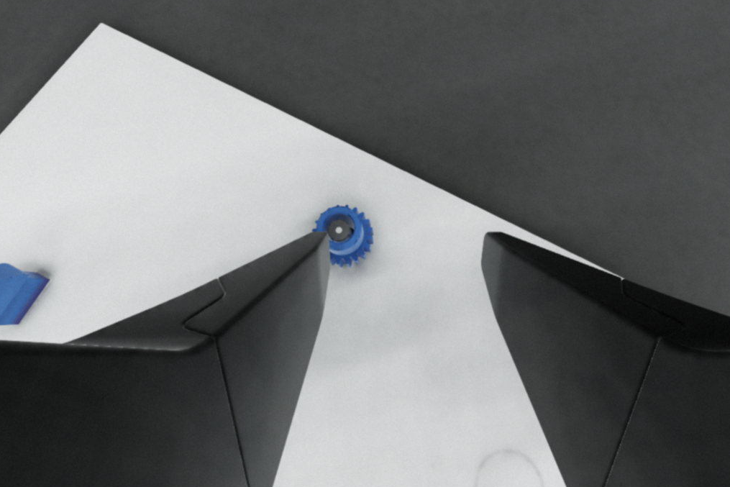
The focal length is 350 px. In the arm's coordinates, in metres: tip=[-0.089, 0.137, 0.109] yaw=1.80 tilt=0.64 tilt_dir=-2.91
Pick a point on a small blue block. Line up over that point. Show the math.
Small blue block: pixel (12, 296)
Where the gripper would land: (398, 269)
Offset right in the image ≈ -0.135 m
Offset up in the image ≈ -0.011 m
Image right, in the arm's axes = (cos(yaw), sin(yaw)) = (cos(1.80), sin(1.80)) = (-0.227, 0.974)
Image up, in the arm's axes = (-sin(yaw), cos(yaw)) = (-0.974, -0.227)
Move = offset right × image right + offset up × image up = -0.135 × (-0.227, 0.974) + (-0.011) × (-0.974, -0.227) = (0.041, -0.129) m
Target = tip + move = (-0.089, 0.137) + (0.041, -0.129) = (-0.048, 0.008) m
Distance to move = √(0.041² + (-0.129)²) = 0.135 m
Lined up already (within 0.02 m)? 0.135 ≥ 0.02, so no
